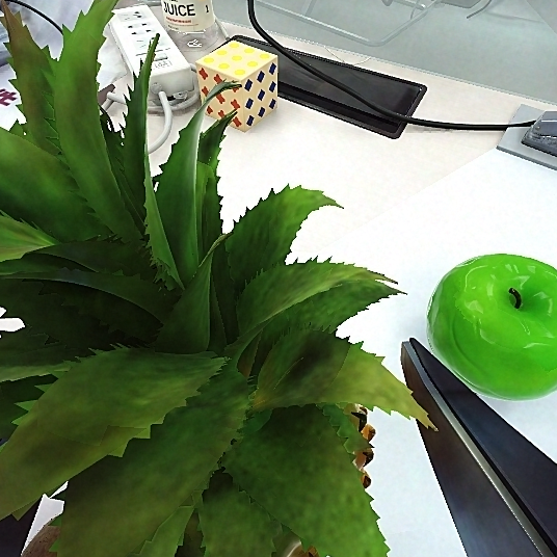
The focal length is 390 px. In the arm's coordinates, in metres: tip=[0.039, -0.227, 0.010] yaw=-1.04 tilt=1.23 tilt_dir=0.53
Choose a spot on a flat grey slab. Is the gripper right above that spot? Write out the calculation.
Flat grey slab: at (508, 146)
Spot straight below the gripper: (232, 384)
Error right in the picture ≈ 0.250 m
Error up in the picture ≈ 0.260 m
Picture right, in the arm's axes = (cos(yaw), sin(yaw)) = (cos(-1.04), sin(-1.04)) = (0.506, -0.862)
Picture up, in the arm's axes = (-sin(yaw), cos(yaw)) = (0.862, 0.506)
Move = error right * picture right + error up * picture up = 0.250 * (0.506, -0.862) + 0.260 * (0.862, 0.506) = (0.351, -0.084) m
Goal = tip + move = (0.039, -0.227) + (0.351, -0.084) = (0.390, -0.311) m
Distance to move = sqrt(0.351^2 + (-0.084)^2) = 0.361 m
Lined up (within 0.02 m)? 0.361 >= 0.02, so no
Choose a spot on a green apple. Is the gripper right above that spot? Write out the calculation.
Green apple: at (534, 349)
Spot straight below the gripper: (232, 384)
Error right in the picture ≈ 0.136 m
Error up in the picture ≈ 0.030 m
Picture right, in the arm's axes = (cos(yaw), sin(yaw)) = (cos(-1.04), sin(-1.04)) = (0.506, -0.862)
Picture up, in the arm's axes = (-sin(yaw), cos(yaw)) = (0.862, 0.506)
Move = error right * picture right + error up * picture up = 0.136 * (0.506, -0.862) + 0.030 * (0.862, 0.506) = (0.095, -0.102) m
Goal = tip + move = (0.039, -0.227) + (0.095, -0.102) = (0.134, -0.329) m
Distance to move = sqrt(0.095^2 + (-0.102)^2) = 0.139 m
Lined up (within 0.02 m)? 0.139 >= 0.02, so no
